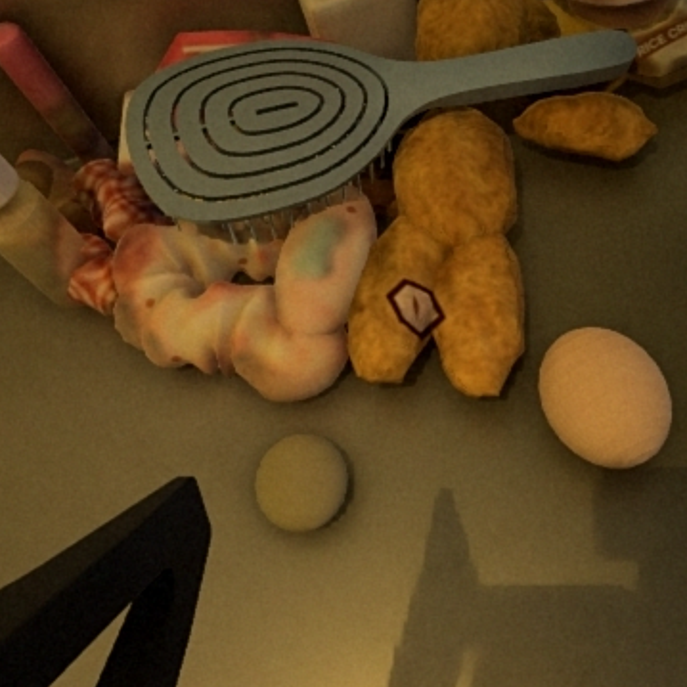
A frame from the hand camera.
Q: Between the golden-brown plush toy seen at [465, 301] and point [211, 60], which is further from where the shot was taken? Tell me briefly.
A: The more distant is point [211, 60].
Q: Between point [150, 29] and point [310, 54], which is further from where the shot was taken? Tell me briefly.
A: The more distant is point [150, 29].
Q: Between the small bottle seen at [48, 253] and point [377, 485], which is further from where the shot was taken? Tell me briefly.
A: The more distant is the small bottle seen at [48, 253].
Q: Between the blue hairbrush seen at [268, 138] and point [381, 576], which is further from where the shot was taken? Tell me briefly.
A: The more distant is the blue hairbrush seen at [268, 138].
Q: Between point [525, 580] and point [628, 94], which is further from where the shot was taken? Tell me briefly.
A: The more distant is point [628, 94].
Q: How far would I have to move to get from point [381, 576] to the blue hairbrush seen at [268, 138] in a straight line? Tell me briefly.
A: 18.4cm or so.
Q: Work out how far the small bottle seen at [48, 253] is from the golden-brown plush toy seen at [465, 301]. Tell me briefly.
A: Close to 18.6cm.
